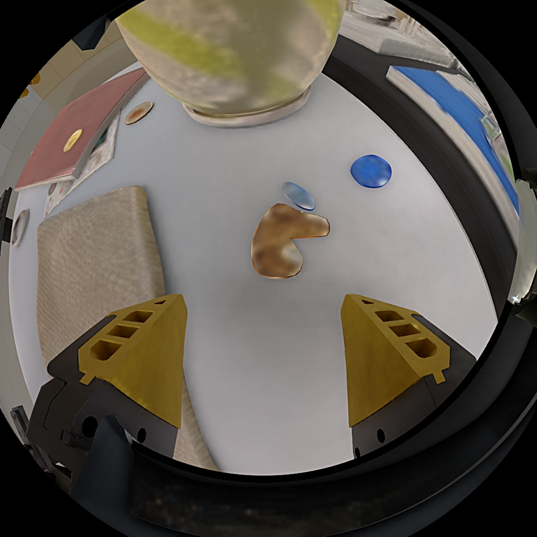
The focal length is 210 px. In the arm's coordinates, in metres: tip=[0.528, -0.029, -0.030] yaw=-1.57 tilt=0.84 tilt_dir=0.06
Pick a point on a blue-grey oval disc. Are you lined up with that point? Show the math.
Blue-grey oval disc: at (290, 187)
Spot straight below the gripper: (268, 302)
Gap right in the image ≈ 0.017 m
Gap up in the image ≈ 0.083 m
Image right, in the arm's axes = (cos(yaw), sin(yaw)) = (cos(-1.57), sin(-1.57)) = (0.001, -1.000)
Image up, in the arm's axes = (-sin(yaw), cos(yaw)) = (1.000, 0.001)
Move = gap right * image right + gap up * image up = 0.017 * (0.001, -1.000) + 0.083 * (1.000, 0.001) = (0.083, -0.017) m
Target = tip + move = (0.528, -0.029) + (0.083, -0.017) = (0.611, -0.046) m
Length of the move = sqrt(0.083^2 + (-0.017)^2) = 0.085 m
Lined up (within 0.02 m)? 0.085 >= 0.02, so no
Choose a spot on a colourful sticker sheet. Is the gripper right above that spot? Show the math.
Colourful sticker sheet: at (95, 162)
Spot straight below the gripper: (268, 302)
Gap right in the image ≈ -0.216 m
Gap up in the image ≈ 0.160 m
Image right, in the arm's axes = (cos(yaw), sin(yaw)) = (cos(-1.57), sin(-1.57)) = (0.001, -1.000)
Image up, in the arm's axes = (-sin(yaw), cos(yaw)) = (1.000, 0.001)
Move = gap right * image right + gap up * image up = -0.216 * (0.001, -1.000) + 0.160 * (1.000, 0.001) = (0.160, 0.216) m
Target = tip + move = (0.528, -0.029) + (0.160, 0.216) = (0.688, 0.187) m
Length of the move = sqrt(0.160^2 + 0.216^2) = 0.269 m
Lined up (within 0.02 m)? 0.269 >= 0.02, so no
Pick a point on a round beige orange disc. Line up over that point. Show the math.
Round beige orange disc: at (148, 105)
Spot straight below the gripper: (268, 302)
Gap right in the image ≈ -0.158 m
Gap up in the image ≈ 0.244 m
Image right, in the arm's axes = (cos(yaw), sin(yaw)) = (cos(-1.57), sin(-1.57)) = (0.001, -1.000)
Image up, in the arm's axes = (-sin(yaw), cos(yaw)) = (1.000, 0.001)
Move = gap right * image right + gap up * image up = -0.158 * (0.001, -1.000) + 0.244 * (1.000, 0.001) = (0.244, 0.158) m
Target = tip + move = (0.528, -0.029) + (0.244, 0.158) = (0.772, 0.129) m
Length of the move = sqrt(0.244^2 + 0.158^2) = 0.291 m
Lined up before the move (within 0.02 m)? 0.291 >= 0.02, so no
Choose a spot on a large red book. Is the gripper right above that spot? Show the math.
Large red book: at (101, 108)
Spot straight below the gripper: (268, 302)
Gap right in the image ≈ -0.266 m
Gap up in the image ≈ 0.284 m
Image right, in the arm's axes = (cos(yaw), sin(yaw)) = (cos(-1.57), sin(-1.57)) = (0.001, -1.000)
Image up, in the arm's axes = (-sin(yaw), cos(yaw)) = (1.000, 0.001)
Move = gap right * image right + gap up * image up = -0.266 * (0.001, -1.000) + 0.284 * (1.000, 0.001) = (0.284, 0.266) m
Target = tip + move = (0.528, -0.029) + (0.284, 0.266) = (0.812, 0.237) m
Length of the move = sqrt(0.284^2 + 0.266^2) = 0.389 m
Lined up (within 0.02 m)? 0.389 >= 0.02, so no
